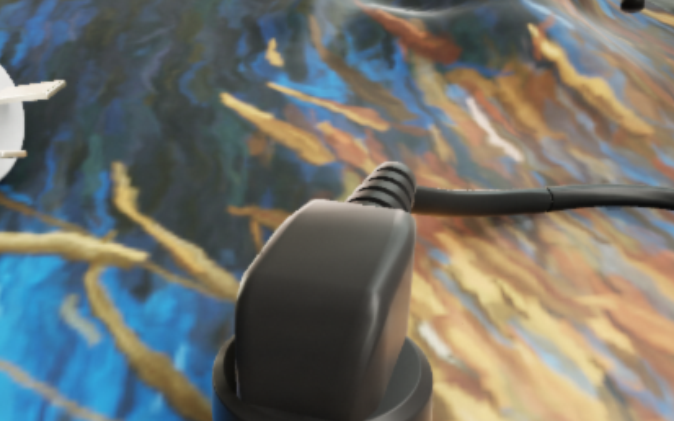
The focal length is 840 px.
whether point x=252, y=183 is farther from the viewer than point x=240, y=372
(yes/no)
Yes.
Relative to the camera, is the black power cord plug near x=309, y=323 farther off than point x=288, y=12? (yes/no)
No.
depth check: point x=288, y=56 beyond point x=101, y=410? (yes/no)
Yes.
How much farther from the camera is point x=394, y=13 than point x=103, y=87? (in centimeters)
4.0
Next, the distance between point x=288, y=56 and the black power cord plug near x=309, y=323. (in centimeters)
15.3
I'm wondering how far point x=394, y=13 is from point x=240, y=372. (in centimeters)
17.9
What distance separates point x=101, y=410 from point x=103, y=87? (in centimeters)
11.1
